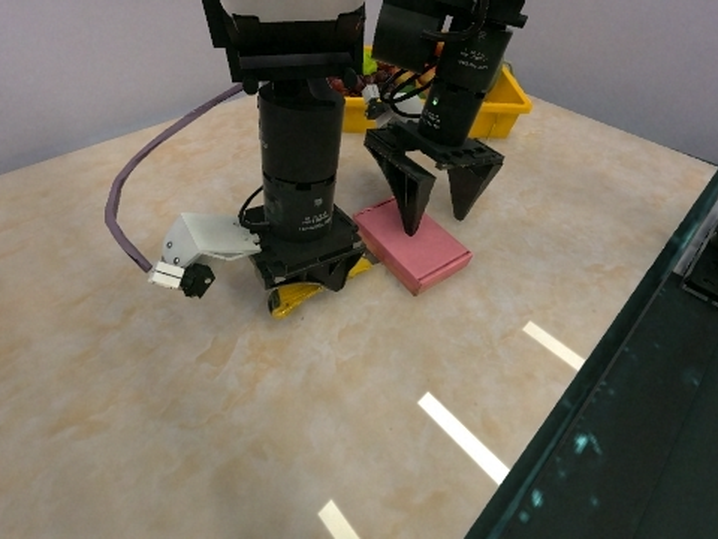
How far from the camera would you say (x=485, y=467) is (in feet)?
0.895

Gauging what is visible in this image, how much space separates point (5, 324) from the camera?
318 millimetres

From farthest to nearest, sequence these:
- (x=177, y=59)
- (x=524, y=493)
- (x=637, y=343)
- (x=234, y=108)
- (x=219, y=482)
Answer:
1. (x=234, y=108)
2. (x=177, y=59)
3. (x=637, y=343)
4. (x=524, y=493)
5. (x=219, y=482)

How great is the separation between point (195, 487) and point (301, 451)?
0.083m

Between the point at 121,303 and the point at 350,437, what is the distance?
27.7 cm

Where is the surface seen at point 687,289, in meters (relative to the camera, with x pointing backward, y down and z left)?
(-0.405, 0.023, -0.380)

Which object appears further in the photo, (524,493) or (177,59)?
(177,59)

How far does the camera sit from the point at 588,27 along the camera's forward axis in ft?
2.197

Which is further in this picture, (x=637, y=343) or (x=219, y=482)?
(x=637, y=343)

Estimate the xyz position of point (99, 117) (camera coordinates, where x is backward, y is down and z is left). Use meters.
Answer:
(-0.525, -0.250, 0.430)

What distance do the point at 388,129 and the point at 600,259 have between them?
30.9 centimetres

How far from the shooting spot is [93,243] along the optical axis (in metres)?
0.392

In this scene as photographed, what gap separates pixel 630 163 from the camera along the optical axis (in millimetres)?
573

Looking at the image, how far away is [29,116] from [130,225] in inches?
10.22

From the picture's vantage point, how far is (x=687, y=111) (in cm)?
63.5

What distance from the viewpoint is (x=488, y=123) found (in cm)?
57.6

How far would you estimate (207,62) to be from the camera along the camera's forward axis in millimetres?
590

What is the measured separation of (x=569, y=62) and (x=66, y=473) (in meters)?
1.010

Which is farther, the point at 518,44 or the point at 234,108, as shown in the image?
the point at 518,44

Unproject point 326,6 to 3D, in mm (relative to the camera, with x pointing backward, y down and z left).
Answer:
(-141, -113, 14)

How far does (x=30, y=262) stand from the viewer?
14.46 inches

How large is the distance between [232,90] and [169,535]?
35.2 centimetres

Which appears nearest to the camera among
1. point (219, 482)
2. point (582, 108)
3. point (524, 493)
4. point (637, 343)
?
point (219, 482)
